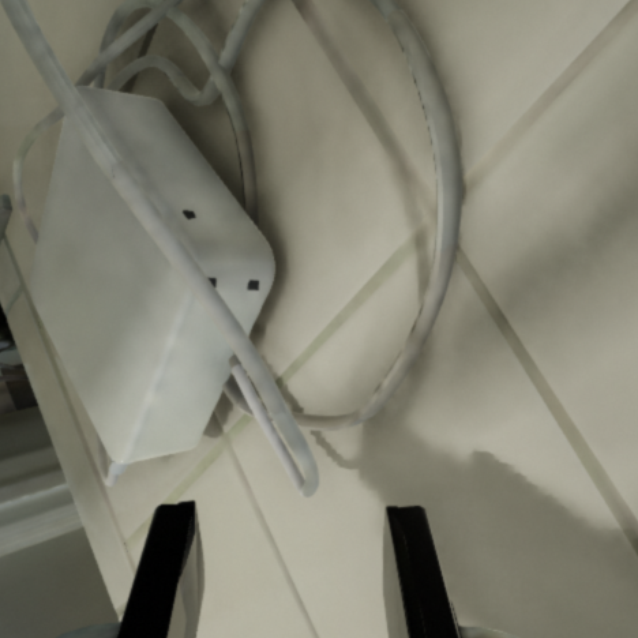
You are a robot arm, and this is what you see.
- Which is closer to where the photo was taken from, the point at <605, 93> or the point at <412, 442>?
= point at <605, 93>
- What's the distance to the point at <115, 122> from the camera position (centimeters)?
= 19
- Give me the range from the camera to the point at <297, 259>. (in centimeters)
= 19
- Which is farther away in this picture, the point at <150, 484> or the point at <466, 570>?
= point at <150, 484>
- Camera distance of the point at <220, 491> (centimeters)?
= 24
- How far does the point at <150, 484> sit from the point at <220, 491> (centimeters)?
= 5
